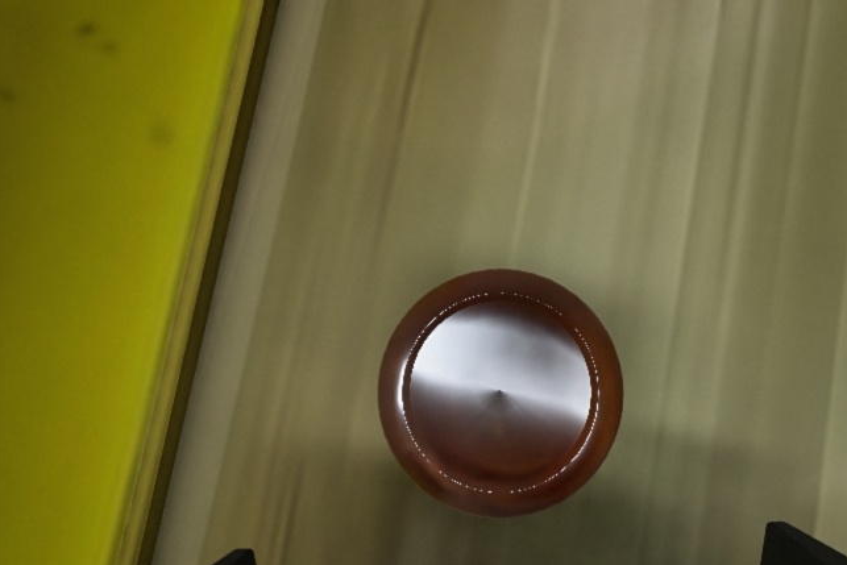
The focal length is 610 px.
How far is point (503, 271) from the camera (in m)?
0.154
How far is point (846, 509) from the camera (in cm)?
20.8
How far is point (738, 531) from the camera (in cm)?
20.7
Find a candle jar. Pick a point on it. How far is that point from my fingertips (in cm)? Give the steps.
Where the fingertips would meet: pixel (509, 562), depth ≈ 10.8 cm
Candle jar: pixel (486, 387), depth ≈ 15.1 cm
Forward = object depth - fingertip depth = 15.1 - 10.8 = 4.3 cm
Right of the fingertips ≈ -0.5 cm
Down from the fingertips ≈ -2.4 cm
Distance = √(forward² + right² + down²) = √(4.3² + (-0.5)² + (-2.4)²) = 4.9 cm
